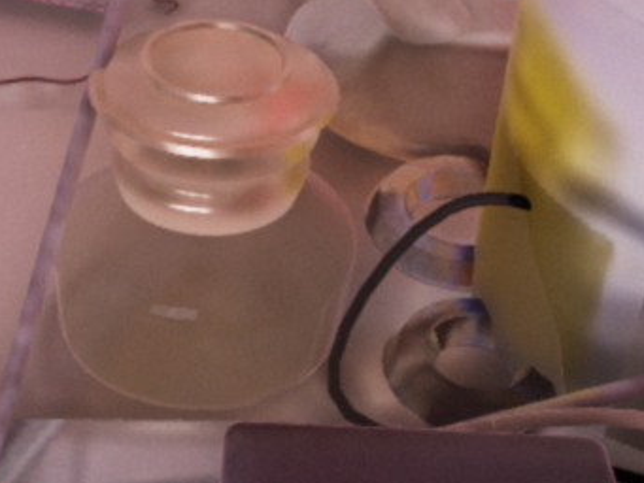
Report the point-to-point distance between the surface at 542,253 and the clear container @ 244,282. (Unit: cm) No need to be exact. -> 7
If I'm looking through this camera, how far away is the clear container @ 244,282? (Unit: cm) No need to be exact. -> 35
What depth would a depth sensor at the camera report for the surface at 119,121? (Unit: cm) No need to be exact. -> 33
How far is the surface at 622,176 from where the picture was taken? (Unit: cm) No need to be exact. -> 33
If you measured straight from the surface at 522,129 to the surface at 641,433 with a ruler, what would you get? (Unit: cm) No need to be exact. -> 8
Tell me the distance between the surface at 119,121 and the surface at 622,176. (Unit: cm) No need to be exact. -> 10
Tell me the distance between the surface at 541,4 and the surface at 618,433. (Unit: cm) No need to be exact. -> 10
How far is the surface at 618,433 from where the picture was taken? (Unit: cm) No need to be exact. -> 38
